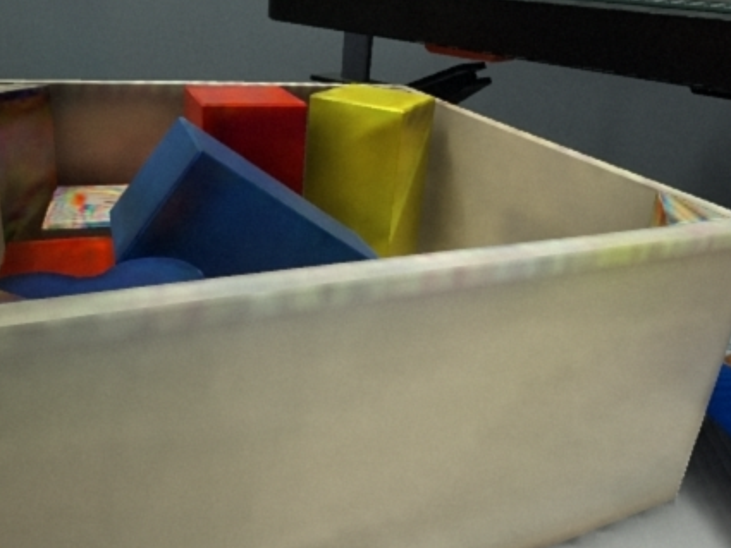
Operator: what depth is the spot at 126,86 at
(in centimeters)
Robot: 16.8 cm.
Operator: Please tell me the depth of the spot at 7,4 as seen from the camera. (in centimeters)
Robot: 109.2 cm.
Operator: Straight-line distance, the spot at 195,430 to the spot at 494,468? (in centimeters)
Robot: 5.0 cm.
Operator: So how far away from us is the spot at 494,468 in this picture? (in centimeters)
Robot: 10.1 cm.
Operator: What is the depth value of the spot at 353,397? (in centimeters)
Robot: 8.2 cm.
Operator: Can you tell how far the spot at 281,279 is from the camera? (in centimeters)
Robot: 7.1 cm.
